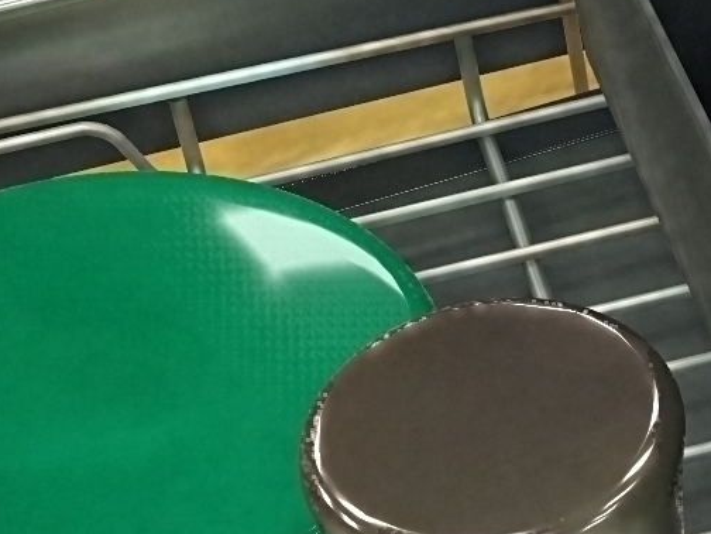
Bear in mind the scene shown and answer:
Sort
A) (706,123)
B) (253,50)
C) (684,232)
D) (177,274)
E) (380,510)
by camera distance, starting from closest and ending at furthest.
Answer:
(380,510) → (706,123) → (684,232) → (177,274) → (253,50)

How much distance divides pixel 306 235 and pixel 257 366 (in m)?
0.055

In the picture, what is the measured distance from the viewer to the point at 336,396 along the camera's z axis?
0.481 metres

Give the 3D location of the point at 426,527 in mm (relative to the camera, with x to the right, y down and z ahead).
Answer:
(13, 49, 446)

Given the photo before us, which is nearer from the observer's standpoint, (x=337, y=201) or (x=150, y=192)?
(x=150, y=192)

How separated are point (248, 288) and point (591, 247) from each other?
109mm

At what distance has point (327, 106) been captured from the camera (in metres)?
0.707

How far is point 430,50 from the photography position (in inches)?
27.59

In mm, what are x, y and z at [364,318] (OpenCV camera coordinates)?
(2, 13, 595)

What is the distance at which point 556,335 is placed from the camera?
482 mm

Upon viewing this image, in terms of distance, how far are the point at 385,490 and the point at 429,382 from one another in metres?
0.031

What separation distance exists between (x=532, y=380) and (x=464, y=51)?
23.6cm

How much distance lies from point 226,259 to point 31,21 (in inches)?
4.18

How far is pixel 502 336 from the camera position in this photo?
1.592ft

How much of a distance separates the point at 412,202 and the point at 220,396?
14.4 cm

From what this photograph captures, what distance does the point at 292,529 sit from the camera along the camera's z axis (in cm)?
53.6

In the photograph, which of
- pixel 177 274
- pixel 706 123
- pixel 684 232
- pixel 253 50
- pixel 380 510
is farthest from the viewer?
pixel 253 50

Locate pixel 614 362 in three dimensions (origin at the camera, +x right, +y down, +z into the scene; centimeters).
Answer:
(5.1, 1.9, 47.3)

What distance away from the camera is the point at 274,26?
68.8cm

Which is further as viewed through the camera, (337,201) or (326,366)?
(337,201)

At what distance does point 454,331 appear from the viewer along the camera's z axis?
490 millimetres

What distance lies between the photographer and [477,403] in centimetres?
47.1

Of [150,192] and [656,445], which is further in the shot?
[150,192]
